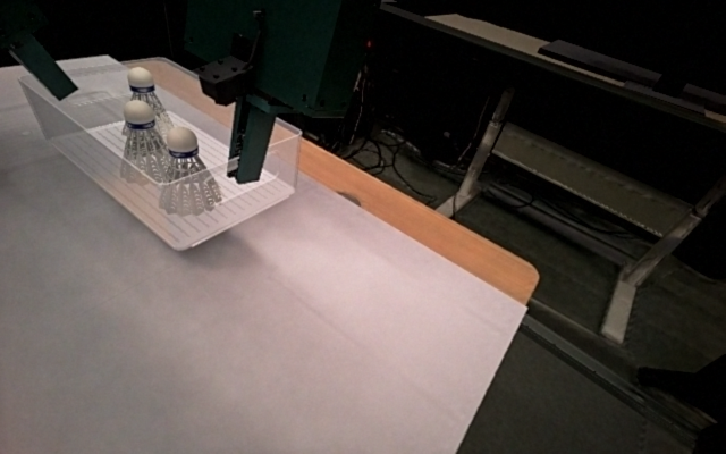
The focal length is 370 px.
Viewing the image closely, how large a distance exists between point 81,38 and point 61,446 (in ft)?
5.343

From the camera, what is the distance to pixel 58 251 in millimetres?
332

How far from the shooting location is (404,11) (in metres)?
1.101

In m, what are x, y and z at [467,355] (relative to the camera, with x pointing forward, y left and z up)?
(0.322, -0.090, -0.111)

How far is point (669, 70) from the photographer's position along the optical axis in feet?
3.781

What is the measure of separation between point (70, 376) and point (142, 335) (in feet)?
0.155

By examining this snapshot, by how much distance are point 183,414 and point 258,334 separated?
0.245ft

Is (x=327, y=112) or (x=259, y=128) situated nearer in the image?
(x=327, y=112)

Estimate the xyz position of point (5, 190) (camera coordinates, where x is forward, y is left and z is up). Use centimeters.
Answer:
(37.8, 36.1, 3.7)

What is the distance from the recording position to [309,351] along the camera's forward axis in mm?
300

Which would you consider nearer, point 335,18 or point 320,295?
point 335,18

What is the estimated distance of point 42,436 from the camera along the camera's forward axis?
8.93 inches

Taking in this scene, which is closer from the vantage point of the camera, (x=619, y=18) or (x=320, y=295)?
(x=320, y=295)

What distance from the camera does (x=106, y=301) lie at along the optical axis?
0.303 meters

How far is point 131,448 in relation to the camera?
23.0 cm

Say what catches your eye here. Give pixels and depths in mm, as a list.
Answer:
- white shuttlecock [179, 140]: 334 mm

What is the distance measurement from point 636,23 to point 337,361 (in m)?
1.386

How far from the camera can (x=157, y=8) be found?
1.411 m
